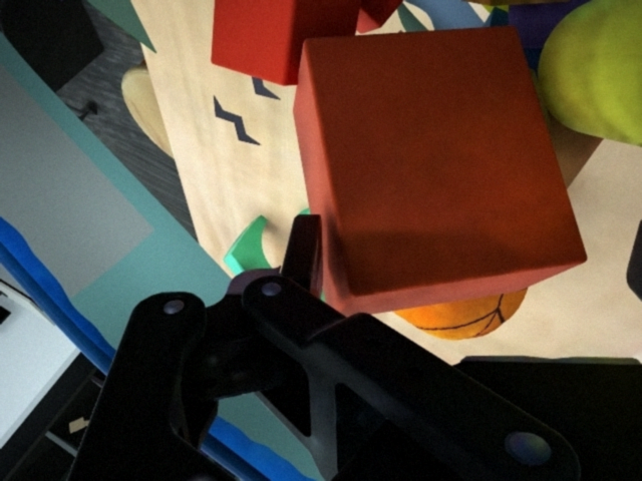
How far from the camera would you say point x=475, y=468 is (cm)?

6.8 cm

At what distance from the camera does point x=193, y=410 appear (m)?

0.111 m

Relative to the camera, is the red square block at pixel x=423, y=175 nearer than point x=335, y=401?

No

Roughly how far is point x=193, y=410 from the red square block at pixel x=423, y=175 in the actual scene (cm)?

8.2 cm

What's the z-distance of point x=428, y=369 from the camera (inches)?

3.2 in

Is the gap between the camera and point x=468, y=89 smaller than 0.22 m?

Yes

